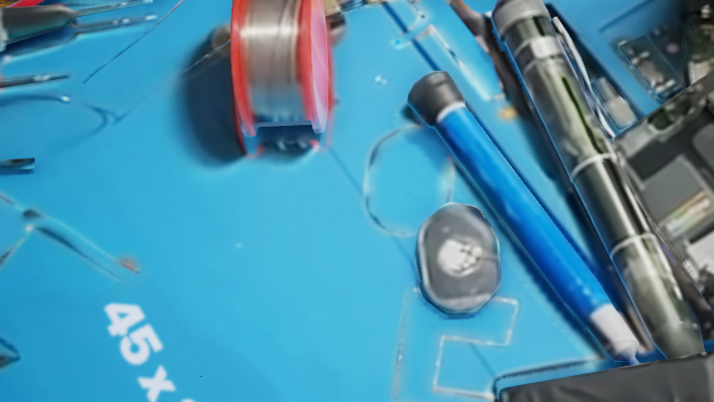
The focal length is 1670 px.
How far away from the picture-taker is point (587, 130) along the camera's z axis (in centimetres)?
40.9

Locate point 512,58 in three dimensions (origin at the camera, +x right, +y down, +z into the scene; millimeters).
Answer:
(40, -37, 428)

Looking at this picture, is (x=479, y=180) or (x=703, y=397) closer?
(x=703, y=397)

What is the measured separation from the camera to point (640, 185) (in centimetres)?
40.7

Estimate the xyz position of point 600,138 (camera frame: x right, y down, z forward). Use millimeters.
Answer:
(60, -15, 408)

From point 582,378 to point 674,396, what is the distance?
0.022 meters

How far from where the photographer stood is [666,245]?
0.399 metres

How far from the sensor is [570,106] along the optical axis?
16.23 inches

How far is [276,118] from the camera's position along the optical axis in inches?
16.44

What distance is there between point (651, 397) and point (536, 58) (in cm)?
9.2

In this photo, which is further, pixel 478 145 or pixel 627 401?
pixel 478 145

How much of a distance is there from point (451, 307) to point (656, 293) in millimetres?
49

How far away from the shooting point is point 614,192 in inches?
15.79

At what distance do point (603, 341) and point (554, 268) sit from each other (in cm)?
2.1

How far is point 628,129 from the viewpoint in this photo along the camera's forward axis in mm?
414

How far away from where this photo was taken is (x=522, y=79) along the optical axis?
425 millimetres
